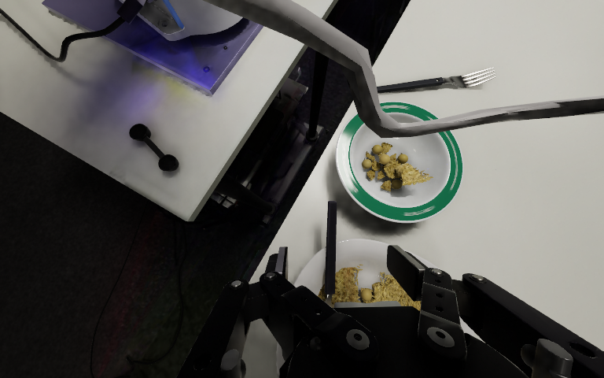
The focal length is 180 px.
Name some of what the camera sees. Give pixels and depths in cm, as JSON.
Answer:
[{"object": "fork", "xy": [432, 83], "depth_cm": 30.3}, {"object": "rice", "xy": [344, 290], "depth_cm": 23.7}, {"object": "black double-ended measuring spoon", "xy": [142, 130], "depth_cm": 26.6}]

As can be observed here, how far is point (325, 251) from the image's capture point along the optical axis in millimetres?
219

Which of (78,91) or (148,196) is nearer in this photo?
(148,196)

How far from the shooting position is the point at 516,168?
0.288 meters

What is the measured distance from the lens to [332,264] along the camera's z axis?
0.216 meters

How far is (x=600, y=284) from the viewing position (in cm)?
25.6

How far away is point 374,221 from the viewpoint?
0.269 metres

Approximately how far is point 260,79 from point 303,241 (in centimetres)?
25.6

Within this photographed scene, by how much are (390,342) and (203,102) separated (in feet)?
1.103

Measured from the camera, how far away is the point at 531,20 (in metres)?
0.346

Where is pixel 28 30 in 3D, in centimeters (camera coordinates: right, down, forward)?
(-44.8, -26.0, 30.2)

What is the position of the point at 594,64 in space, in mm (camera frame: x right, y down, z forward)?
(521, -221, 328)

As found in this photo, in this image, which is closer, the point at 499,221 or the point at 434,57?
the point at 499,221

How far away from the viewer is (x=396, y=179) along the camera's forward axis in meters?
0.278

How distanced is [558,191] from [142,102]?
2.126ft

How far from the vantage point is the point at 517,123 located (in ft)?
0.996

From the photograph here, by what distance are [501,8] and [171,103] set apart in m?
0.622

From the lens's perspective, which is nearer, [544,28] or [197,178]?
[197,178]
